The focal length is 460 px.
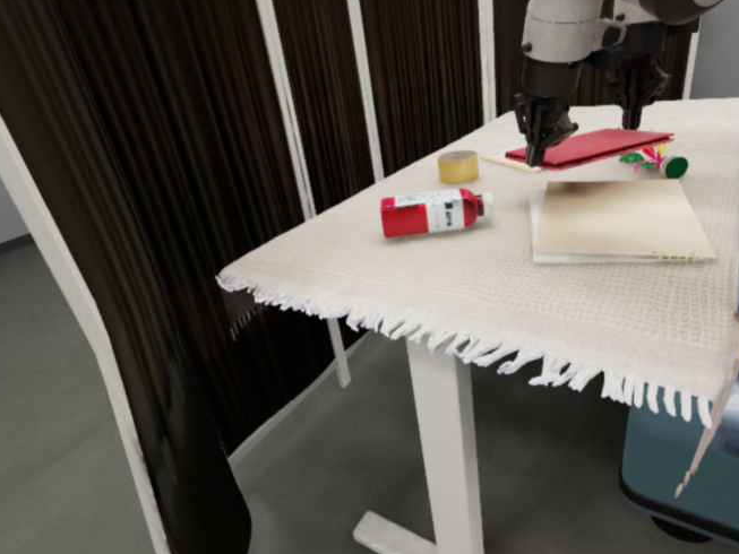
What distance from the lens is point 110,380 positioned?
1.887ft

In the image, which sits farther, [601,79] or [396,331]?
[601,79]

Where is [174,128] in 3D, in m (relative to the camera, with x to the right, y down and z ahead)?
(-0.403, -0.309, 0.966)

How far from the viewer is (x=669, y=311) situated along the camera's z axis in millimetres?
480

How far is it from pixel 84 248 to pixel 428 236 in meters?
0.488

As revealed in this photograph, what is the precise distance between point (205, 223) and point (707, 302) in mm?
951

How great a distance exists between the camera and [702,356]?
413 mm

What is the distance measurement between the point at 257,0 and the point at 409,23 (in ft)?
2.061

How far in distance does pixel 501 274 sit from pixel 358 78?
1143mm

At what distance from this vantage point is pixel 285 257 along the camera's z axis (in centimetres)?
78.2

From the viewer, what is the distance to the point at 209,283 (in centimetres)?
109.9

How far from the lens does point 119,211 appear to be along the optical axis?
666 millimetres

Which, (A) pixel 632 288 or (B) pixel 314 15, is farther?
(B) pixel 314 15

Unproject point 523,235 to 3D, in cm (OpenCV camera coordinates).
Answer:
(24.1, -6.5, 70.7)

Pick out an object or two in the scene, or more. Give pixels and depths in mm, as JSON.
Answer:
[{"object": "beige stationery", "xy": [566, 219], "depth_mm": 706}, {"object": "red bottle", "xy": [437, 211], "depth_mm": 744}, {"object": "feathered shuttlecock", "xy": [671, 164], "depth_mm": 802}, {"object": "red book", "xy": [594, 148], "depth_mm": 718}, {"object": "yellow tape roll", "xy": [448, 171], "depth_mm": 982}]

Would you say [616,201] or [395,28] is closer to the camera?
[616,201]

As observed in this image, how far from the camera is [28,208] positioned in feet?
1.567

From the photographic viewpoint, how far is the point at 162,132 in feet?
3.120
